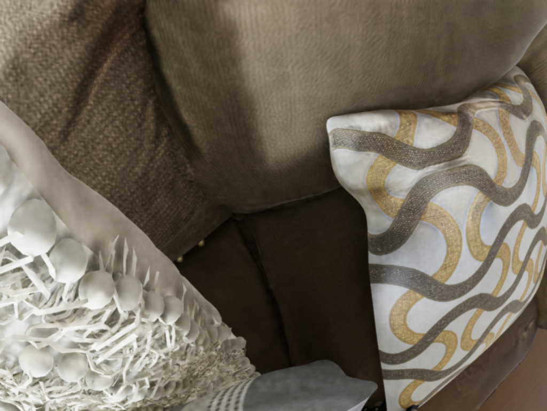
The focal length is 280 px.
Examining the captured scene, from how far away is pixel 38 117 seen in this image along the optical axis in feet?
0.424

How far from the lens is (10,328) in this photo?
0.220ft

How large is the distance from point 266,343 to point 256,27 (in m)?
0.416

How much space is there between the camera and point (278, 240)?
0.412 m

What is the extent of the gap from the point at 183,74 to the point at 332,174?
0.676 ft

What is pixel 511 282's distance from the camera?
0.274 metres

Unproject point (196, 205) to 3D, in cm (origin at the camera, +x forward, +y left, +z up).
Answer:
(31.5, 9.0, 0.0)

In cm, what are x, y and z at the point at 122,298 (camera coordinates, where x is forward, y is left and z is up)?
(10.3, 6.5, -4.0)

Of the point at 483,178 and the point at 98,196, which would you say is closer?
the point at 98,196

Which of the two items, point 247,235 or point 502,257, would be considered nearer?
point 502,257

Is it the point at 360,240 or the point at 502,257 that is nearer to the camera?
the point at 502,257

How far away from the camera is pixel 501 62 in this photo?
0.240 meters

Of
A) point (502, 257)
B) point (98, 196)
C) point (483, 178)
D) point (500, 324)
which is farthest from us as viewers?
point (500, 324)

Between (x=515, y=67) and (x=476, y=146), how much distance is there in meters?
0.307

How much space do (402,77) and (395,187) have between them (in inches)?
4.11

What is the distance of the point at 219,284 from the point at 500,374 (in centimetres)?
63.7

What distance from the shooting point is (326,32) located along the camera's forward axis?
0.164 m

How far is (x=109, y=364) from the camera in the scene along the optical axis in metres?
0.118

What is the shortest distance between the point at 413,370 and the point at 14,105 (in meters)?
0.467

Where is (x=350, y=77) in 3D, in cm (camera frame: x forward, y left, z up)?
(19.6, -6.0, 9.9)

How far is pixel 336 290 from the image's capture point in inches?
15.98

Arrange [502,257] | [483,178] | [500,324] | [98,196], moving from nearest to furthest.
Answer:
[98,196], [483,178], [502,257], [500,324]

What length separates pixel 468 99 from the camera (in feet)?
0.926
